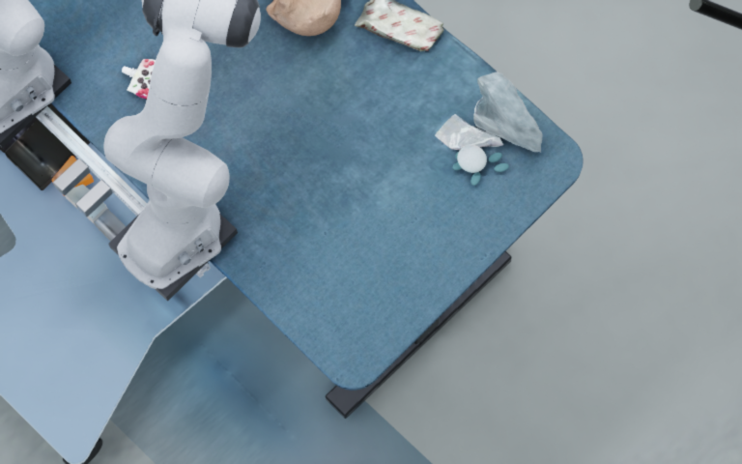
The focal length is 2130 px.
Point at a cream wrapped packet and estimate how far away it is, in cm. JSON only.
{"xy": [413, 26], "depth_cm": 452.9}
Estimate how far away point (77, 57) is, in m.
4.551
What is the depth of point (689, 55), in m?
5.314
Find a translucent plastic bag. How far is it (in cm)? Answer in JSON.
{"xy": [497, 112], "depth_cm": 437.9}
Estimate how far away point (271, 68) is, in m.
4.526
